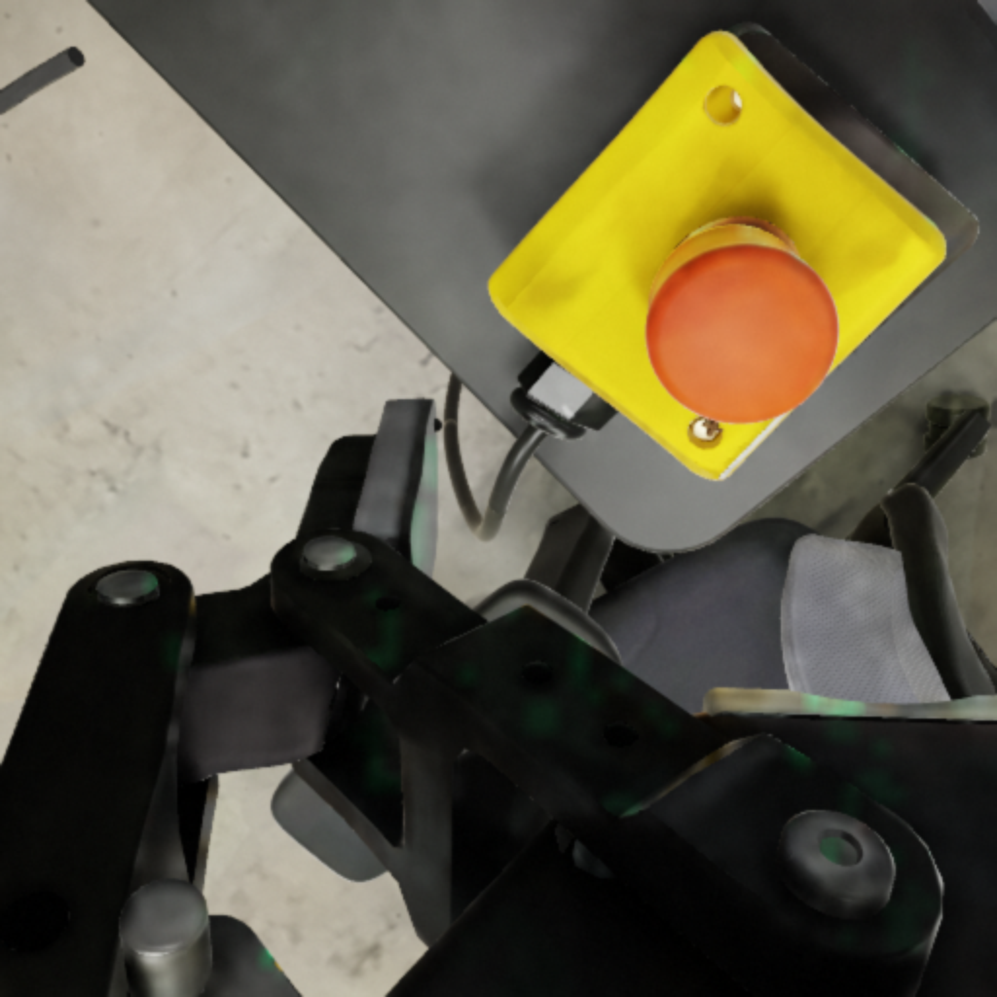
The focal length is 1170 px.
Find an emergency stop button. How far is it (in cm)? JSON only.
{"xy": [758, 308], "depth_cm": 22.1}
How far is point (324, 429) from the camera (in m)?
1.209
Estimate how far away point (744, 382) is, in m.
0.227
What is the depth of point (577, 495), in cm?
34.5
